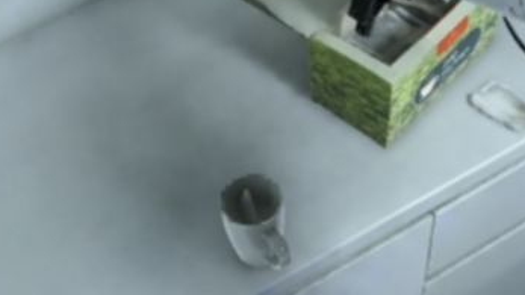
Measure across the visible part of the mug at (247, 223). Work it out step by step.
True size ≈ 6.5 cm
Edges: (225, 227), (284, 218)
Size in pixels = sqrt((284 - 225)^2 + (227 - 218)^2) = 60 px
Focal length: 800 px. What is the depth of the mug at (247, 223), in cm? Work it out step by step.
Distance from the camera = focal length * true size / size in pixels = 800 * 6.5 / 60 = 86.7 cm
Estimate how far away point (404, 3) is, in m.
1.134
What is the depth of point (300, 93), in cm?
112.2
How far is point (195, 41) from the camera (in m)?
1.216
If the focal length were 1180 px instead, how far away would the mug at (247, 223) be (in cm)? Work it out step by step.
Distance from the camera = focal length * true size / size in pixels = 1180 * 6.5 / 60 = 127.8 cm
